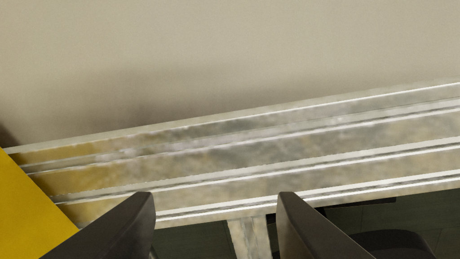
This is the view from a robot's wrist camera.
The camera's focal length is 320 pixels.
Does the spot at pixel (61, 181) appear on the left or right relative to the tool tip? left
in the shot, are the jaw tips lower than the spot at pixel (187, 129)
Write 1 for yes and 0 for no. 1
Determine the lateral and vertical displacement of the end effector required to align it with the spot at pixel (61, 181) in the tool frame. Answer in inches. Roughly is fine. 4 left, then 3 down
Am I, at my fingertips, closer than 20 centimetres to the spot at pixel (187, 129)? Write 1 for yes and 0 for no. 1
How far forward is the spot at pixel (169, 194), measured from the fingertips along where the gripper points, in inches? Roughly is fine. 4
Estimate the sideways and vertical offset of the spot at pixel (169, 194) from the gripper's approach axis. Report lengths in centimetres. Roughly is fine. 4 left, then 9 down
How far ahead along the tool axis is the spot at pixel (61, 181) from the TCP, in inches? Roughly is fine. 4
